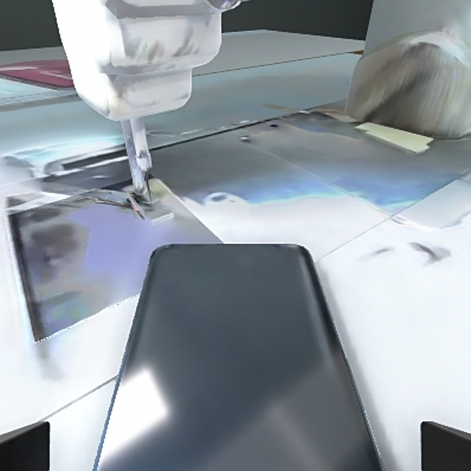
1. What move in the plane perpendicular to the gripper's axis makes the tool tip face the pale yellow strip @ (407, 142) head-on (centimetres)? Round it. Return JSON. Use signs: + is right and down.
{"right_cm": 15, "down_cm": -12}
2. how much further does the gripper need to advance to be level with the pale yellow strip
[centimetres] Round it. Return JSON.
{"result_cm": 19}
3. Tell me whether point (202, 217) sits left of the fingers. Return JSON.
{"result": true}
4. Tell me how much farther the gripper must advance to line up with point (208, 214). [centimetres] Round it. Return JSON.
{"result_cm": 11}
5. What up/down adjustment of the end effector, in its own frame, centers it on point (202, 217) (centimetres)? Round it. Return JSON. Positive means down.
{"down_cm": -6}
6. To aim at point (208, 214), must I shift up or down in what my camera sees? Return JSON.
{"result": "up"}
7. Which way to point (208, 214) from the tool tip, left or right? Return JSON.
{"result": "left"}
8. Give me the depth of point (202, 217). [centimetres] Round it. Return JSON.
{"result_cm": 19}
